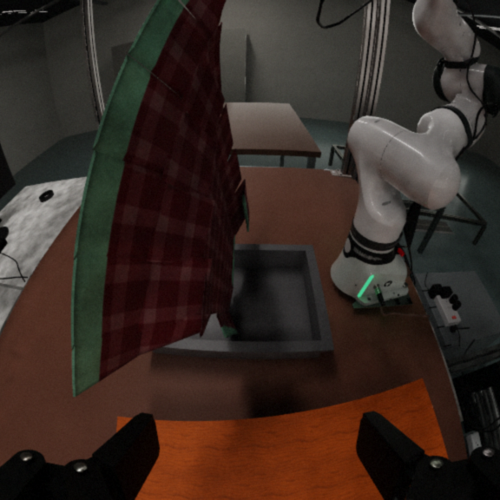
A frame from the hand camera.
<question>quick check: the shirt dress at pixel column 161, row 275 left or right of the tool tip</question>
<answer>Left.</answer>
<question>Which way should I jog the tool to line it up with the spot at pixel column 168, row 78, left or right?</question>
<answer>Left.</answer>
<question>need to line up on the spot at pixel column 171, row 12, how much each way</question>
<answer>6.8 cm left; 27.3 cm up.</answer>
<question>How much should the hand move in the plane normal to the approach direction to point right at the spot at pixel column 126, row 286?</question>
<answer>10.3 cm left; 6.1 cm up.</answer>
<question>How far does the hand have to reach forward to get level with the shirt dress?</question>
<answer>11.6 cm.</answer>
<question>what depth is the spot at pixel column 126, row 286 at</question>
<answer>18.3 cm.</answer>
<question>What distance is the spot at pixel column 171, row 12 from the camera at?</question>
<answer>13.2 cm.</answer>
